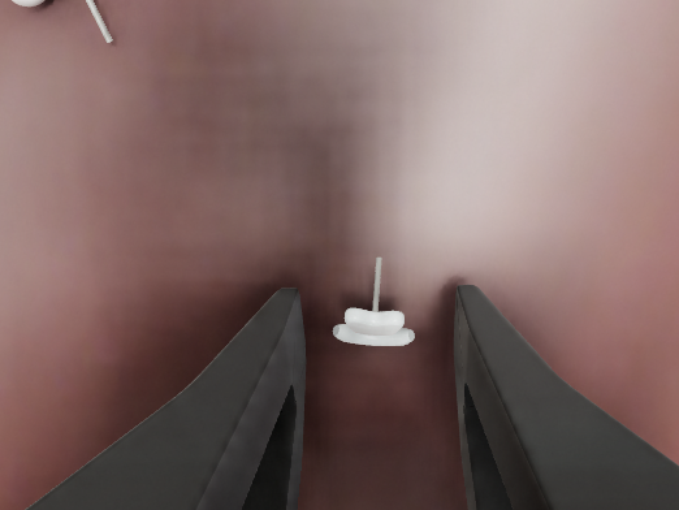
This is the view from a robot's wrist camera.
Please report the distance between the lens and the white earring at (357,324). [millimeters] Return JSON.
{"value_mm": 109}
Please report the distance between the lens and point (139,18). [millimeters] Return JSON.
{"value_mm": 109}
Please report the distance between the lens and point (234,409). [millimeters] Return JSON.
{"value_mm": 75}
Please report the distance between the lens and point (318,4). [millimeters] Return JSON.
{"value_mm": 107}
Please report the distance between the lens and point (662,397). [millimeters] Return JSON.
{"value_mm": 120}
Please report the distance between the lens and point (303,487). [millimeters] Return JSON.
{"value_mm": 128}
